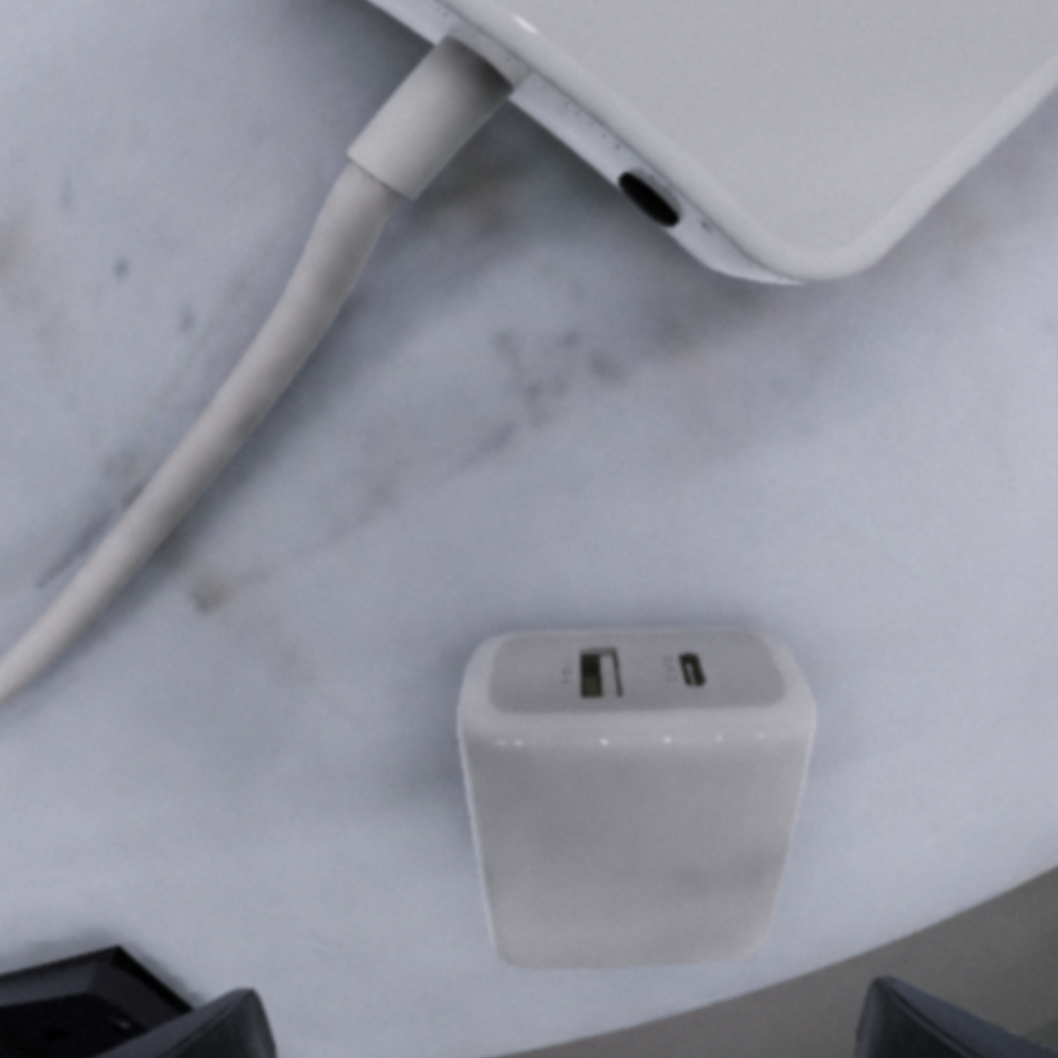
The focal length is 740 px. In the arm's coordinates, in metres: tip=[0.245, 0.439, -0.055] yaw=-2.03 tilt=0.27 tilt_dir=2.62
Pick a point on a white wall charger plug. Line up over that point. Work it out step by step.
White wall charger plug: at (617, 834)
Going straight down, the gripper lands at: (560, 922)
Error right in the image ≈ 0.009 m
Error up in the image ≈ 0.019 m
Image right, in the arm's axes = (cos(yaw), sin(yaw)) = (cos(-2.03), sin(-2.03)) = (-0.443, -0.896)
Image up, in the arm's axes = (-sin(yaw), cos(yaw)) = (0.896, -0.443)
Move = error right × image right + error up × image up = 0.009 × (-0.443, -0.896) + 0.019 × (0.896, -0.443) = (0.013, -0.016) m
Goal = tip + move = (0.245, 0.439) + (0.013, -0.016) = (0.258, 0.423) m
Distance to move = √(0.013² + (-0.016)²) = 0.021 m
Lined up to begin with (within 0.02 m)? 0.021 ≥ 0.02, so no
